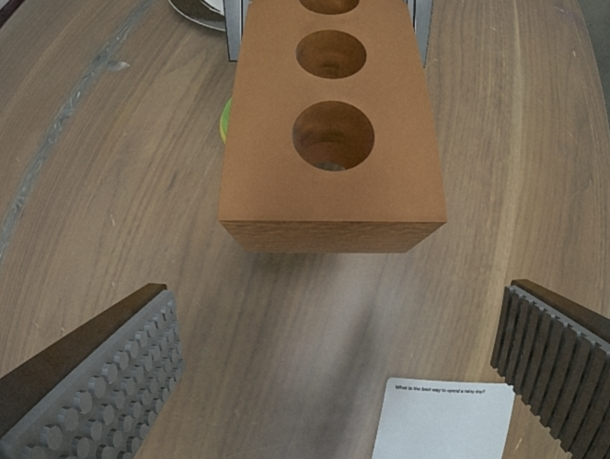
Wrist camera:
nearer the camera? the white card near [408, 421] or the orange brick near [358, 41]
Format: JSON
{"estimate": "orange brick"}
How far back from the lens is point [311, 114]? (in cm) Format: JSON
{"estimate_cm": 9}
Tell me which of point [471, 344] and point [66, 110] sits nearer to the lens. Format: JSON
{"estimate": "point [471, 344]"}
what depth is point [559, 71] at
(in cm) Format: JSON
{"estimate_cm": 24}
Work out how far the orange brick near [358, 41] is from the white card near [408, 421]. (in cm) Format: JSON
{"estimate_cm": 19}
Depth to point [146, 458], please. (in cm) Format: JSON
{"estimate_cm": 16}
